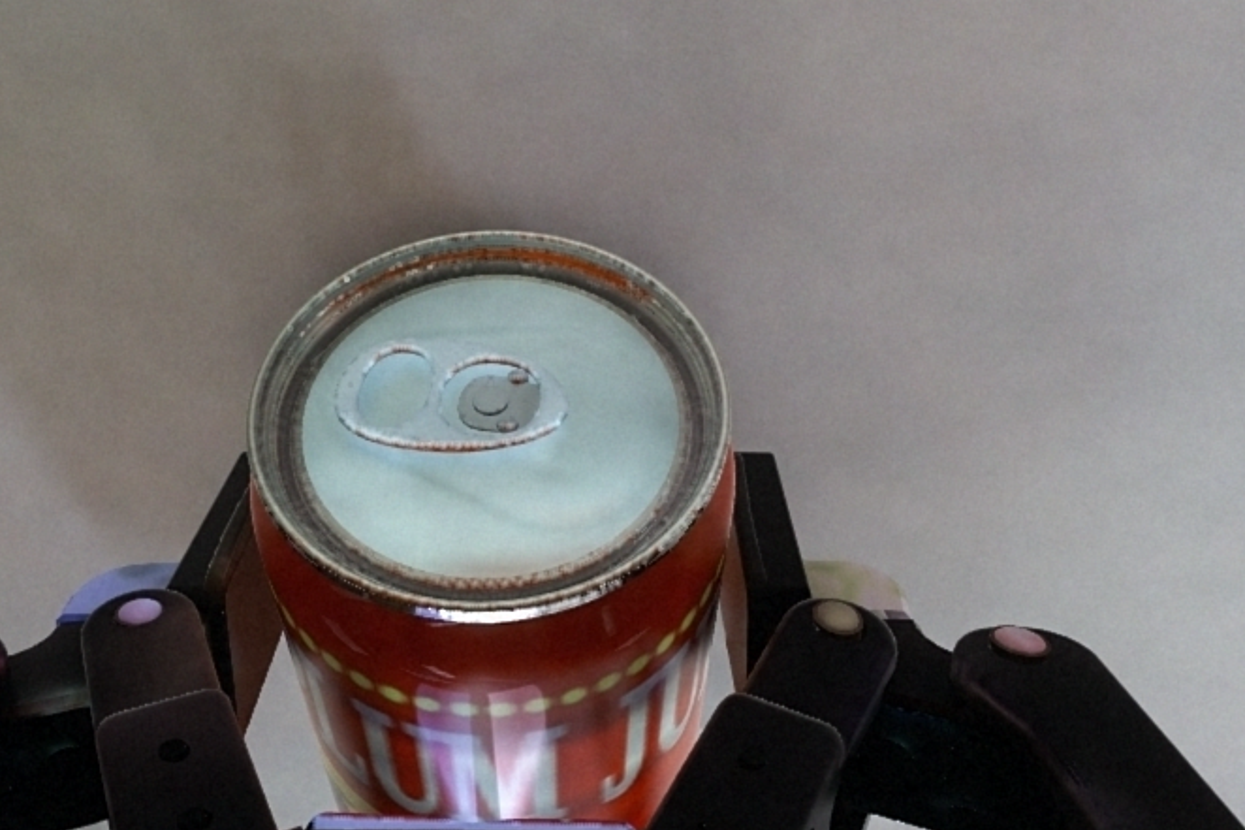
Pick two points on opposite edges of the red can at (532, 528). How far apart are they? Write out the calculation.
True span ≈ 5.2 cm
Edge pixels: (252, 513), (727, 539)
Apparent span = √((727 - 252)² + (539 - 513)²) = 476 px
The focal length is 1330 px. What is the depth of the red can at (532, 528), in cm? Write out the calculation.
Distance from the camera = focal length × true span / apparent span = 1330 × 5.2 / 476 = 14.5 cm
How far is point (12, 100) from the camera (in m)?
0.19
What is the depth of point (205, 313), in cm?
21.4
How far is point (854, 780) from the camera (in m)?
0.14
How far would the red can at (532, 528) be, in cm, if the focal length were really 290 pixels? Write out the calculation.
Distance from the camera = focal length × true span / apparent span = 290 × 5.2 / 476 = 3.2 cm
